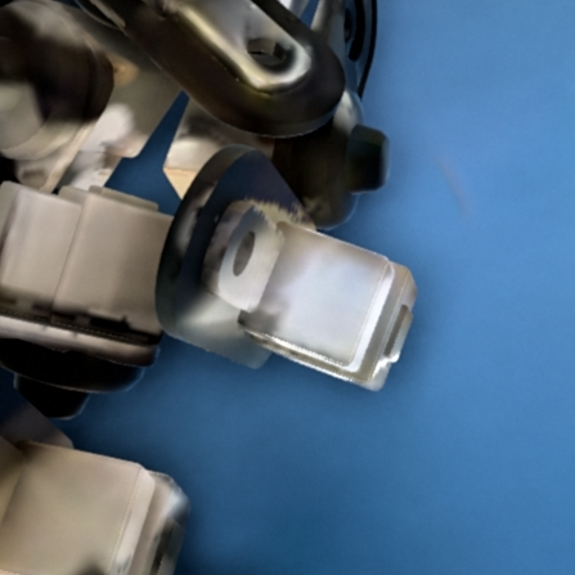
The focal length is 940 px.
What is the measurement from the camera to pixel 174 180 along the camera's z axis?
0.152 meters

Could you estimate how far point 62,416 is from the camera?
0.142 metres

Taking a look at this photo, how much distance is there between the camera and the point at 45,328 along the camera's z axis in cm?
13.1

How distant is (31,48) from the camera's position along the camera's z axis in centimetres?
14.1

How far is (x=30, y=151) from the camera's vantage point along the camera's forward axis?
14.5 centimetres

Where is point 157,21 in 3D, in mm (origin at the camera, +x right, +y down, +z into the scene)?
(-19, -40, 140)

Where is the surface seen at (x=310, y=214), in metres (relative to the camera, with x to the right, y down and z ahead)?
(0.004, -0.012, 0.148)

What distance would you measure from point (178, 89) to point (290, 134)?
3.3 cm

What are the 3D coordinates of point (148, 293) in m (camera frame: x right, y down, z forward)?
(-0.020, 0.001, 0.139)

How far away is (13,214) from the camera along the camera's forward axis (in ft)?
0.430

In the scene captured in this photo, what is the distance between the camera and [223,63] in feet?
0.452

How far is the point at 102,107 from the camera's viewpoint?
14.4 cm

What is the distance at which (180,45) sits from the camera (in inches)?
5.44

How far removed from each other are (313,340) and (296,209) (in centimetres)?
2.2

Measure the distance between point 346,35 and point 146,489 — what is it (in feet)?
0.291

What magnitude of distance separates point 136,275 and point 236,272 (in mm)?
25
